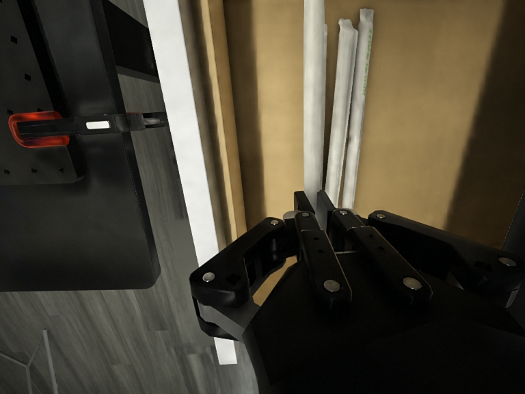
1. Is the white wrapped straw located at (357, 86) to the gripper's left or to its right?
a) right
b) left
a
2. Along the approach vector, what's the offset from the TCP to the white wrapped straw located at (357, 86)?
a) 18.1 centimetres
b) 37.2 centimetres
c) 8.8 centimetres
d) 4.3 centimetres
c
